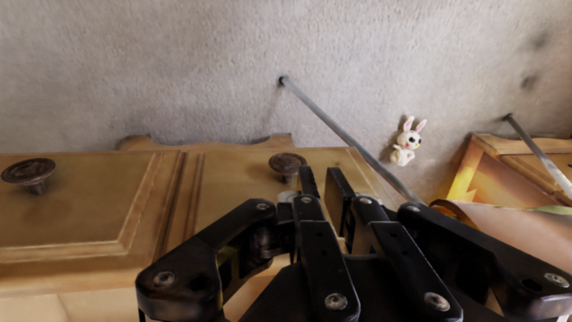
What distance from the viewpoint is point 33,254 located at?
0.600ft

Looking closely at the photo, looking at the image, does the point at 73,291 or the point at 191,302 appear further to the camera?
the point at 73,291

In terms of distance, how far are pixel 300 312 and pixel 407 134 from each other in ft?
2.59

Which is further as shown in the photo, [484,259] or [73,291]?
[73,291]

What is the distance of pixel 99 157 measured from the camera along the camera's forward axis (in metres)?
0.27

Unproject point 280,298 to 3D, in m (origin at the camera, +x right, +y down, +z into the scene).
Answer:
(-0.002, 0.037, 0.084)

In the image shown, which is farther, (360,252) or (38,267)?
(38,267)

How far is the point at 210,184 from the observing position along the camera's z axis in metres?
0.25

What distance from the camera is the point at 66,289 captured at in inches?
7.05

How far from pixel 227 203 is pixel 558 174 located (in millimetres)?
648

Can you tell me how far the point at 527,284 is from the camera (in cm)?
9.3

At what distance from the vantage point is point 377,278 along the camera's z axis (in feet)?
0.30

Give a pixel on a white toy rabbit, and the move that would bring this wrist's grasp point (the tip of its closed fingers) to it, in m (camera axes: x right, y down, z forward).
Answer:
[404, 147], offset (0.291, -0.048, 0.633)

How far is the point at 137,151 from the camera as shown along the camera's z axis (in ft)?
0.98

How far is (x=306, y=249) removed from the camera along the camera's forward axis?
93mm

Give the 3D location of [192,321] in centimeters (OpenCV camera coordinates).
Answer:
(-2.4, 4.1, 8.0)

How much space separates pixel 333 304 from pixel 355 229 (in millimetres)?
54

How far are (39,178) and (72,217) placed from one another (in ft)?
0.12
